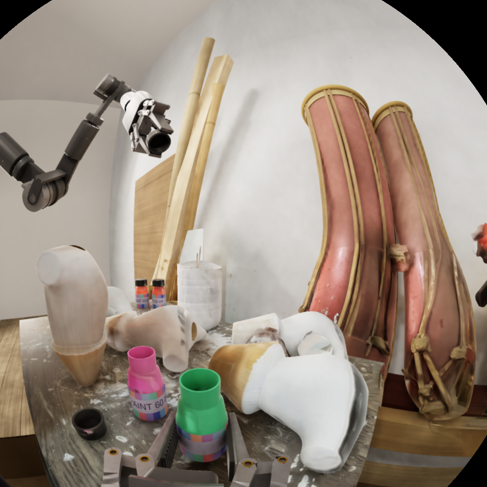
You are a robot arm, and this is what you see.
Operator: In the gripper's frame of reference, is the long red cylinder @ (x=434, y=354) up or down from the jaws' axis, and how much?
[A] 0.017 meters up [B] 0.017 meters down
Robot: B
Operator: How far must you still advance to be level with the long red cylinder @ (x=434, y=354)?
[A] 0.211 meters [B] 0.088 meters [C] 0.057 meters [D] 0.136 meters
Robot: B
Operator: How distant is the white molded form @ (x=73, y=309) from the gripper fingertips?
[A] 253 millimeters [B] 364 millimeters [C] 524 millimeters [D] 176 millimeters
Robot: D
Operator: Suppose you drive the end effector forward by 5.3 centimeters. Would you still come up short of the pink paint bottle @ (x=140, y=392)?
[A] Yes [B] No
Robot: B
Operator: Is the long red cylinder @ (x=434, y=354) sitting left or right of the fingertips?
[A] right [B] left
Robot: A
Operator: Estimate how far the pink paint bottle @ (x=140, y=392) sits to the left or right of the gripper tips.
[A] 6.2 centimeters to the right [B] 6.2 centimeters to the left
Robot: B
